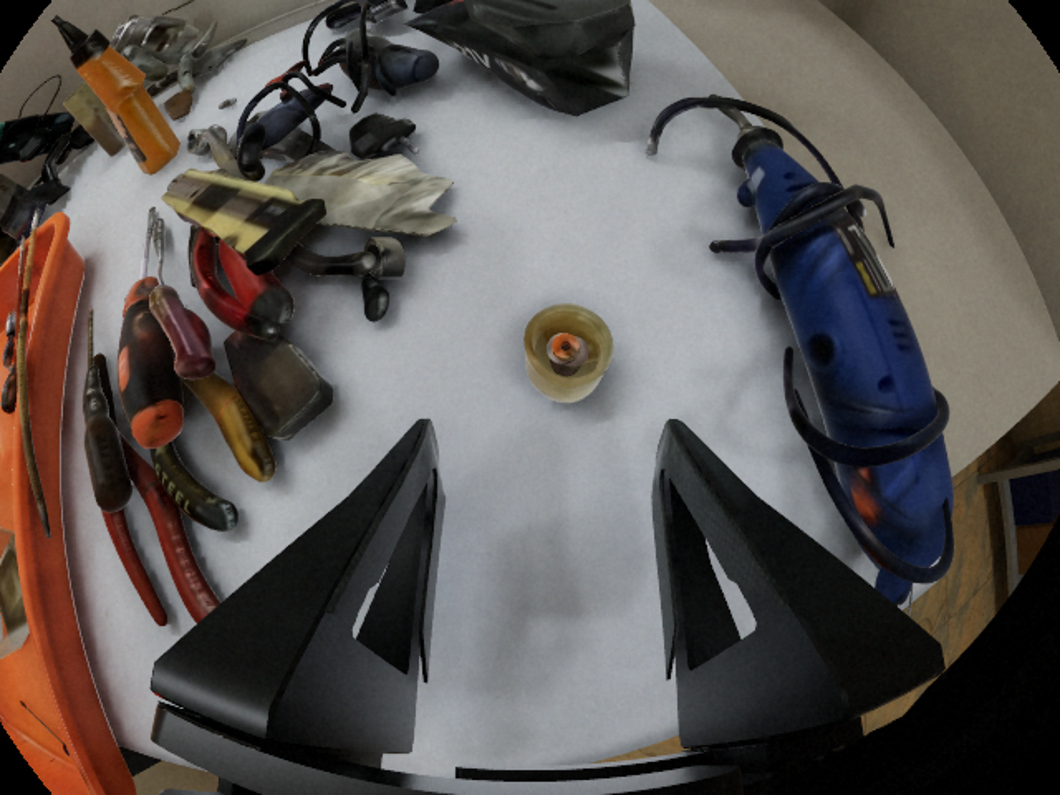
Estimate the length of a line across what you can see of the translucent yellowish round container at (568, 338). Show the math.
Physical size ≈ 3.5 cm
Endpoints: (568, 303), (568, 402)
Apparent size = 402 - 303 = 99 px
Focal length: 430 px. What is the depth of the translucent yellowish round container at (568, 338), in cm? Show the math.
Distance from the camera = focal length · physical size / apparent size = 430 · 3.5 / 99 = 15.2 cm
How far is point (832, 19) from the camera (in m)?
0.287
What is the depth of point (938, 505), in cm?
9.6
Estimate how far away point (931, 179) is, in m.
0.211
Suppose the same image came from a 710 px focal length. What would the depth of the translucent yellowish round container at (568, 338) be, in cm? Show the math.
Distance from the camera = focal length · physical size / apparent size = 710 · 3.5 / 99 = 25.1 cm
